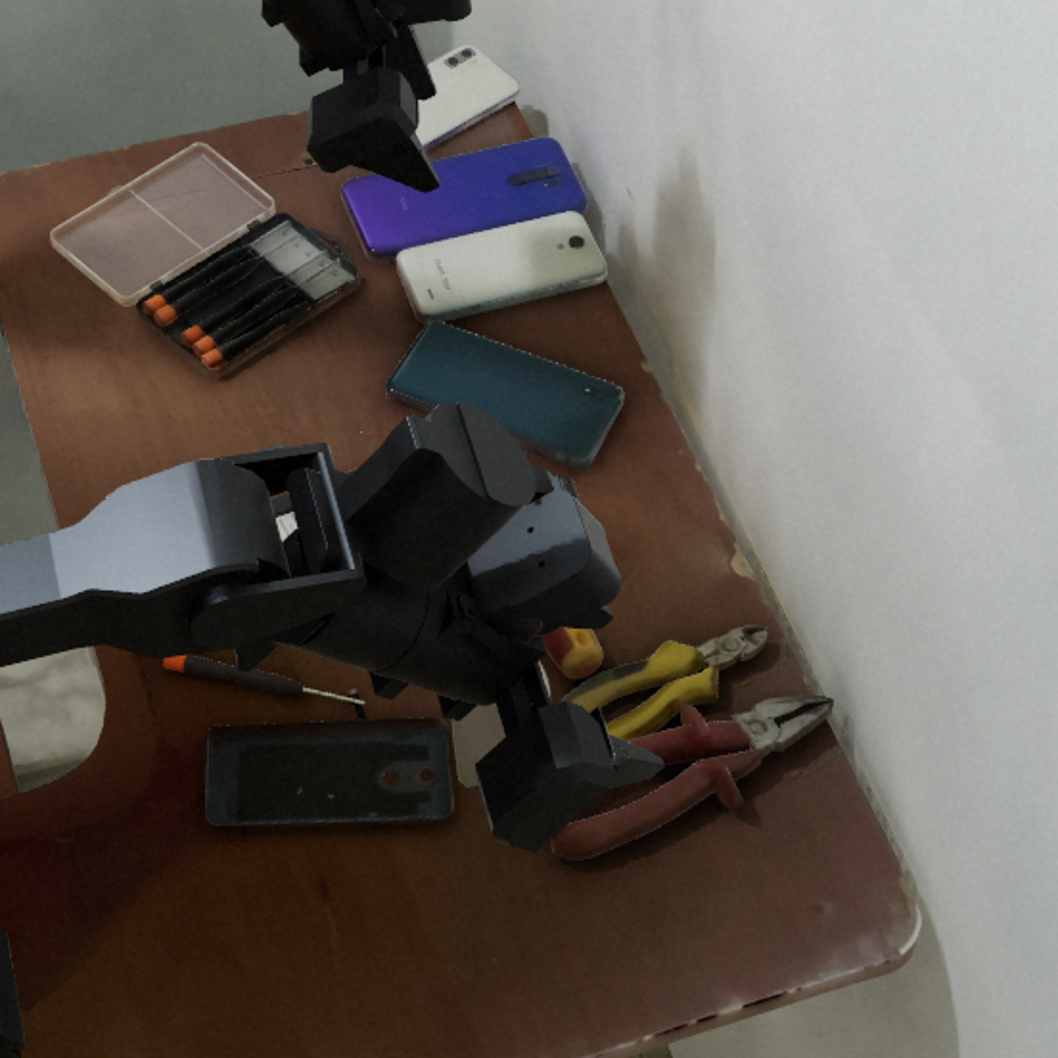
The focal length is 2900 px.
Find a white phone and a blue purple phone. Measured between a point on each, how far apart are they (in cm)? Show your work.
White phone: at (462, 265), depth ≈ 195.1 cm
Blue purple phone: at (472, 181), depth ≈ 200.9 cm
Offset in the image plane ≈ 5.8 cm
Depth offset = 200.9 - 195.1 = 5.8 cm
Straight-line distance = √(offset in the image plane² + depth offset²) = √(5.8² + 5.8²) = 8.2 cm
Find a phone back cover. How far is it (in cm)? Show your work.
Pixel: (252, 759)
Edge pixels: (205, 777), (452, 768)
Apparent span = √((452 - 205)² + (777 - 768)²) = 247 px
Real span ≈ 14.2 cm
Distance from the camera = focal length × real span / apparent span = 2900 × 14.2 / 247 = 166.7 cm
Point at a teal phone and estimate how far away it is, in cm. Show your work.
Pixel: (579, 405)
Edge pixels: (403, 356), (607, 431)
Apparent span = √((607 - 403)² + (431 - 356)²) = 217 px
Real span ≈ 14.4 cm
Distance from the camera = focal length × real span / apparent span = 2900 × 14.4 / 217 = 192.4 cm
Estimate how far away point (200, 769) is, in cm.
167.1
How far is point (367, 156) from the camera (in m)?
1.647
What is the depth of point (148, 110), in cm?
226.3
